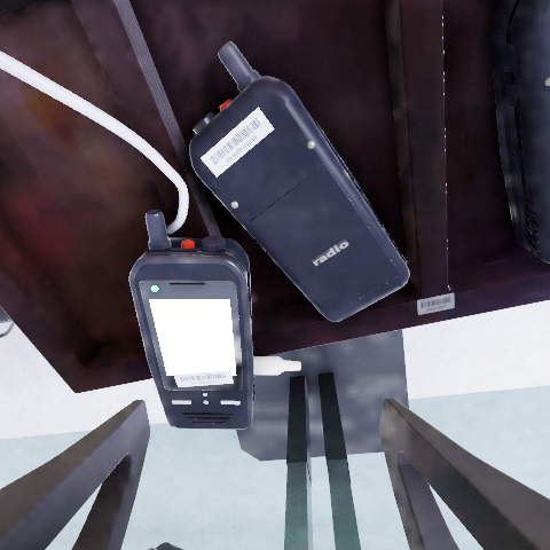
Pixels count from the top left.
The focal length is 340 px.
(1) Which side of the fingers is point (336, 331) on, and how far over?
(1) right 1.7 in
(2) left 1.7 in
Solution: 1
(2) my fingertips and the white cable plug, less than 6 in apart?
(1) No
(2) Yes
Solution: 2
(3) what's the forward distance to point (336, 331) from the fingertips along the gripper's axis
(1) 1.0 in
(2) 1.9 in
(3) 3.7 in
Solution: 3
(4) Could you tell me the side and height adjustment to line the gripper up with point (383, 47)?
(1) right 2.0 in, then down 4.6 in
(2) left 2.0 in, then down 4.6 in
(3) right 2.0 in, then up 4.6 in
(4) left 2.0 in, then up 4.6 in
Solution: 3
